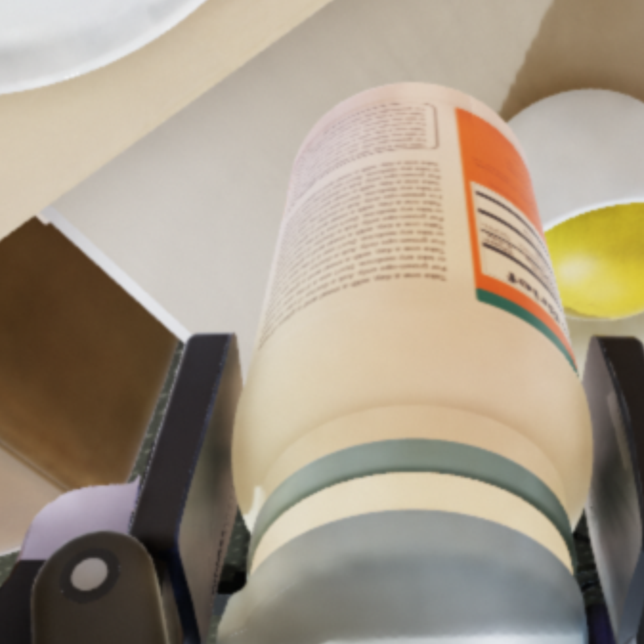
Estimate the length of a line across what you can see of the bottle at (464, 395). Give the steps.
Physical span: about 4.4 cm
Edge pixels: (243, 391), (586, 398)
Span in the image = sqrt((586 - 243)^2 + (398 - 391)^2) = 343 px
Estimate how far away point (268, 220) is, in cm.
36.0
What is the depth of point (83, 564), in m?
0.089
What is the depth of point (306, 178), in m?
0.153
